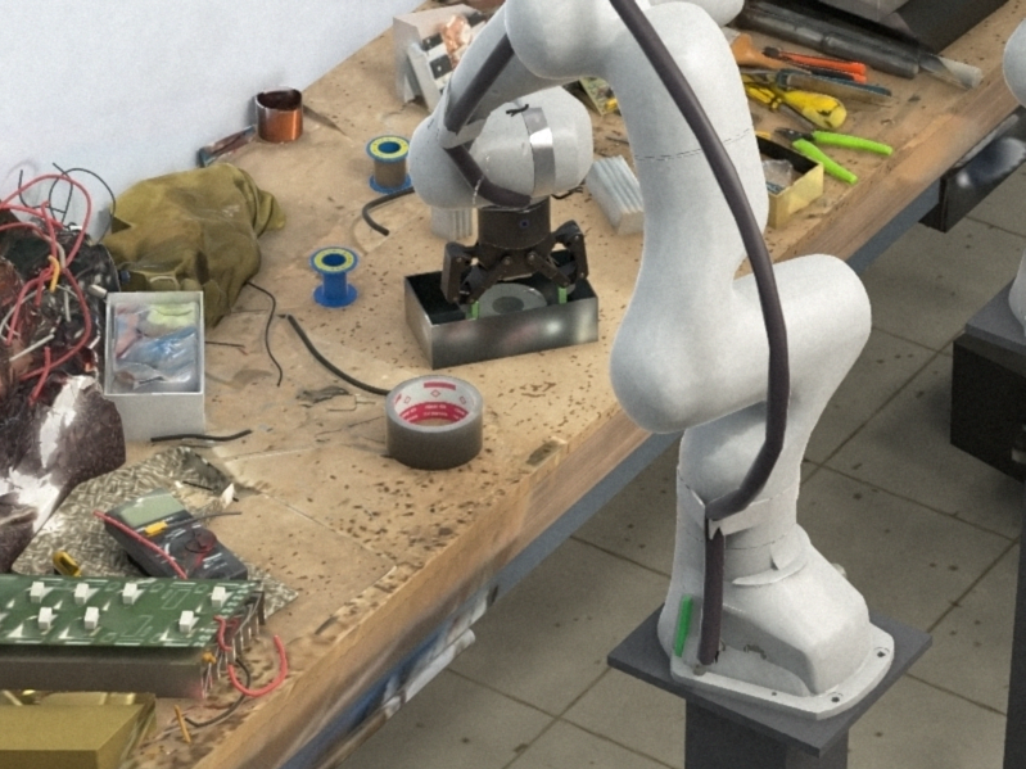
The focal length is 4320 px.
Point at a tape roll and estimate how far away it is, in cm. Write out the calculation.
Pixel: (446, 455)
Opposite edges: (385, 423), (482, 423)
Size in the image = 482 − 385 = 97 px
Physical size ≈ 9.7 cm
Depth = focal length × physical size / size in the image = 4320 × 9.7 / 97 = 432.0 cm
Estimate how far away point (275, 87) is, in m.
4.826
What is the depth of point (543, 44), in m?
3.823
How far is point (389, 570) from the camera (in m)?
4.201
